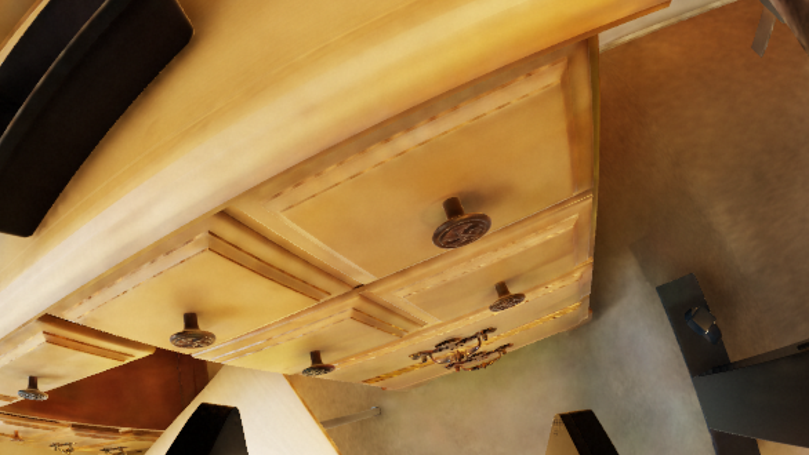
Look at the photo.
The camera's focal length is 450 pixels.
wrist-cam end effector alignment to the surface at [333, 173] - 0.029 m left / 0.036 m up.
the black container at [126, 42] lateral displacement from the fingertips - 0.119 m left.
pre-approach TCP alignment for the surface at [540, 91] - 0.058 m right / 0.071 m up.
